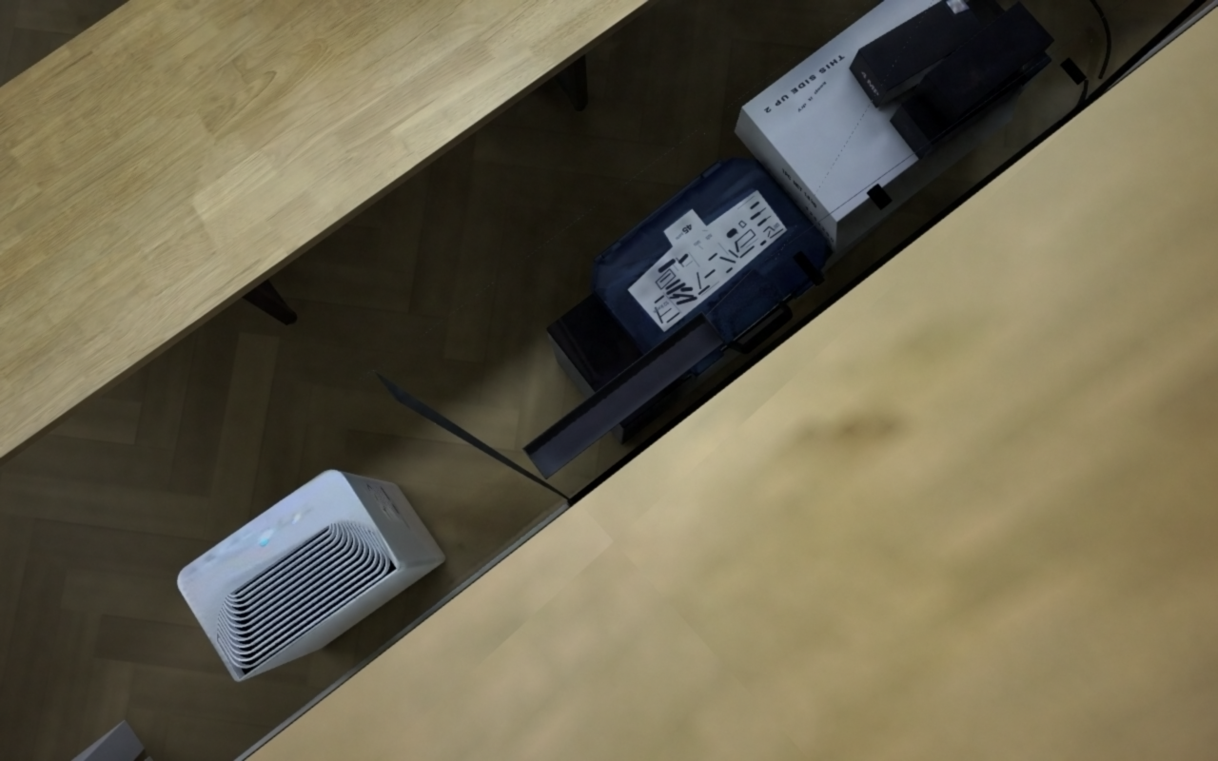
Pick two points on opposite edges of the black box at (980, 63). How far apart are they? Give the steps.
Actual size ≈ 9.9 cm
Edge pixels: (964, 43), (1000, 88)
Size in pixels = sqrt((1000 - 964)^2 + (88 - 43)^2) = 58 px
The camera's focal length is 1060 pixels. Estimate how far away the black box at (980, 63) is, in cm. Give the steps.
Depth = focal length * actual size / size in pixels = 1060 * 9.9 / 58 = 180.9 cm
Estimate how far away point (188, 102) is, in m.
1.72
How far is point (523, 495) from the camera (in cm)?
231.0
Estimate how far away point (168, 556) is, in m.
2.29
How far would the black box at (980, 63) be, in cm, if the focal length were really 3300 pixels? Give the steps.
Depth = focal length * actual size / size in pixels = 3300 * 9.9 / 58 = 563.3 cm
